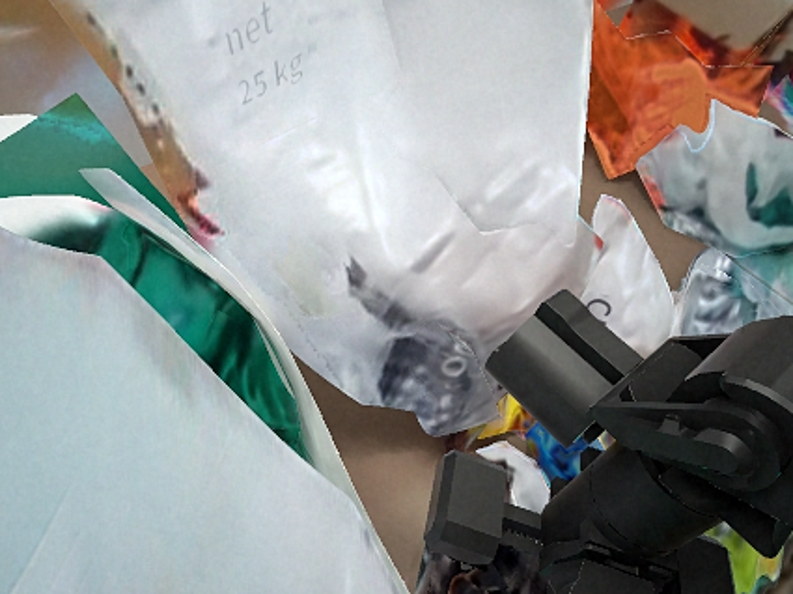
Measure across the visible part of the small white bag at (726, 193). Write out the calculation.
Real span: about 21.4 cm
Edges: (703, 244), (762, 118)
Span in pixels = sqrt((762 - 703)^2 + (244 - 118)^2) = 139 px
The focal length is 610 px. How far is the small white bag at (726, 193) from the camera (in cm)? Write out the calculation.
Distance from the camera = focal length * real span / span in pixels = 610 * 21.4 / 139 = 93.9 cm
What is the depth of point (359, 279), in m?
0.452
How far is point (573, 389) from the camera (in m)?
0.308
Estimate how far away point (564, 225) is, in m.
0.477
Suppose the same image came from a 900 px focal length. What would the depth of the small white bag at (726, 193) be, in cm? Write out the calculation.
Distance from the camera = focal length * real span / span in pixels = 900 * 21.4 / 139 = 138.6 cm
